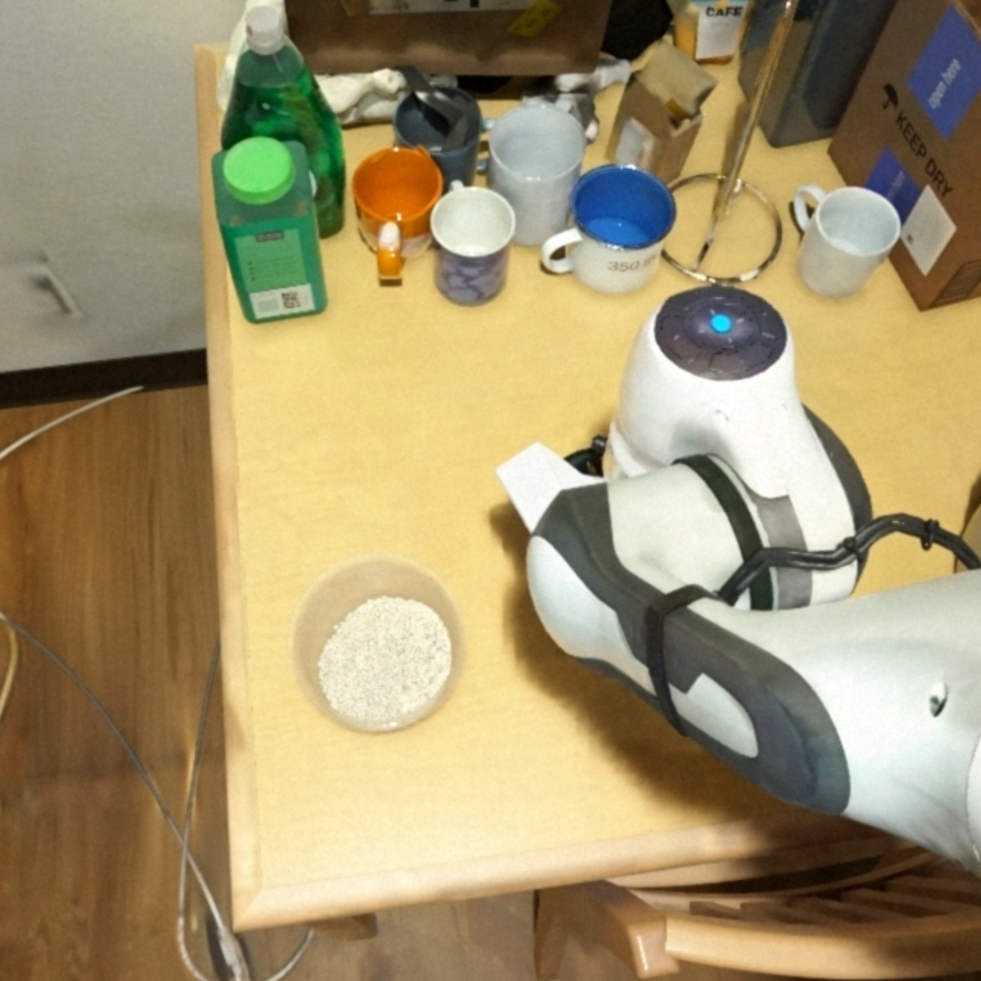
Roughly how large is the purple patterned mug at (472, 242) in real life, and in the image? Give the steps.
Physical size ≈ 11.6 cm
Edges: (472, 187), (472, 306)
Apparent size = 306 − 187 = 119 px
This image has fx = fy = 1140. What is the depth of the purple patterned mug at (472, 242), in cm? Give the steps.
Distance from the camera = focal length × physical size / apparent size = 1140 × 11.6 / 119 = 111.1 cm
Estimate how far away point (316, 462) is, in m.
1.037
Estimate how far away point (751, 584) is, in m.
0.569
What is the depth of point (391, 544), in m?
0.997
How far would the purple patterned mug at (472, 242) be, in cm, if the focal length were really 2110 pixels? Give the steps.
Distance from the camera = focal length × physical size / apparent size = 2110 × 11.6 / 119 = 205.7 cm
